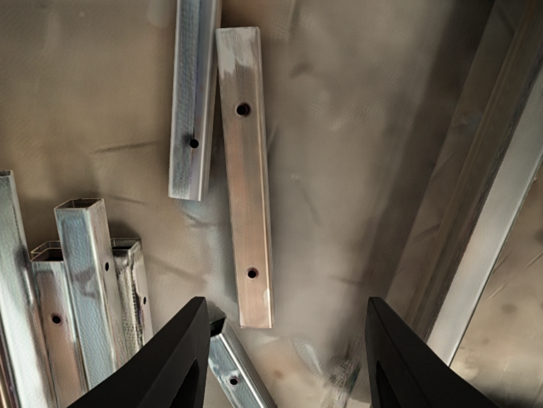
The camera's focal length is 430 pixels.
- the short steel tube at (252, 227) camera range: 0.18 meters
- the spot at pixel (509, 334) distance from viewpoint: 0.21 meters
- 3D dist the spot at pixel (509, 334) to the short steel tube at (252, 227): 0.14 meters
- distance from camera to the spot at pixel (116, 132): 0.19 meters
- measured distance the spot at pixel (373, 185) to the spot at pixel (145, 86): 0.11 meters
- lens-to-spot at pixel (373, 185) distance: 0.19 meters
